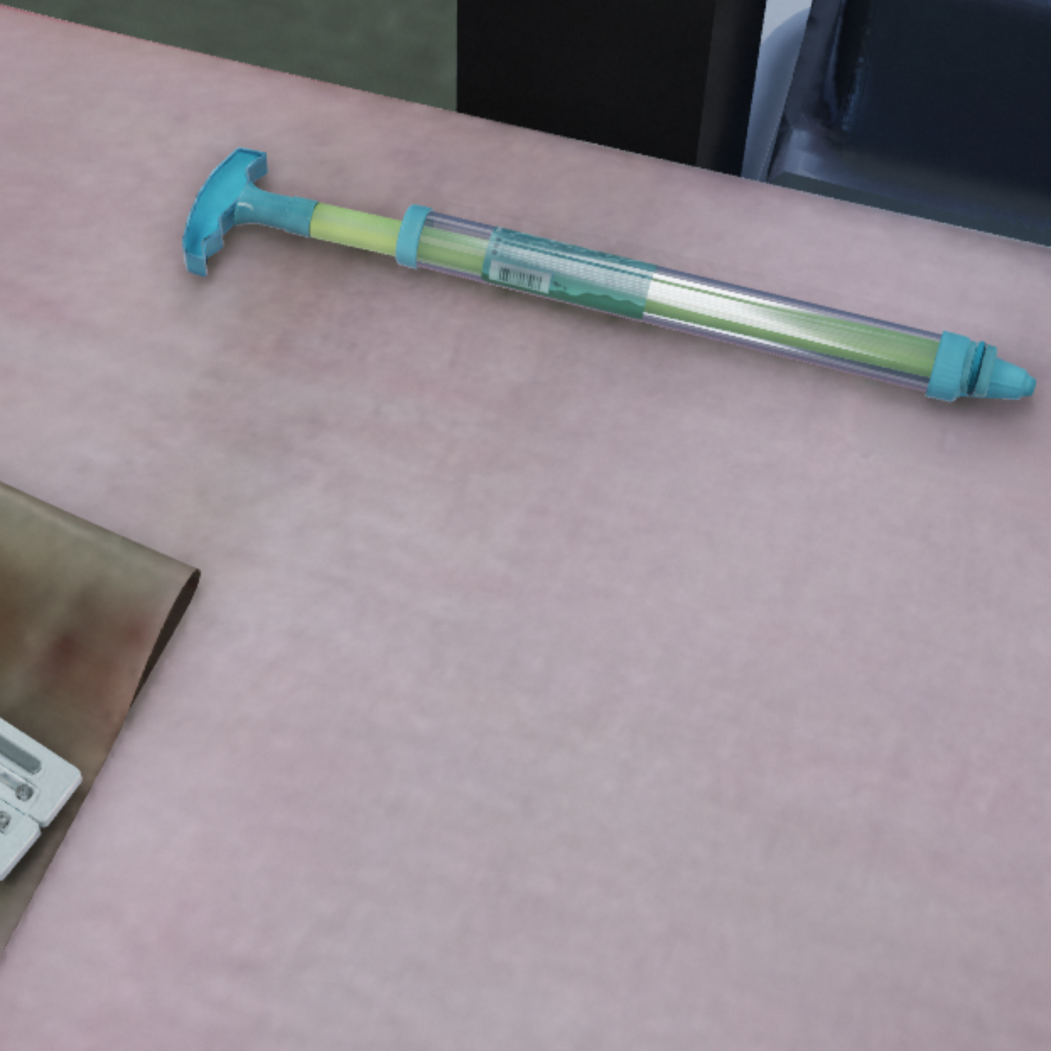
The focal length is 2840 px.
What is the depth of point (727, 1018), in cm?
117.0
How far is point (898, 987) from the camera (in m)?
1.171
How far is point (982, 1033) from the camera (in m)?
1.158
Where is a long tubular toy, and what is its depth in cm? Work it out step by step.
Position in the image: (218, 210)
Endpoints: (192, 206), (966, 336)
Size in pixels = √((966 - 192)² + (336 - 206)²) = 785 px
True size ≈ 37.1 cm
Depth = focal length · true size / size in pixels = 2840 · 37.1 / 785 = 134.2 cm
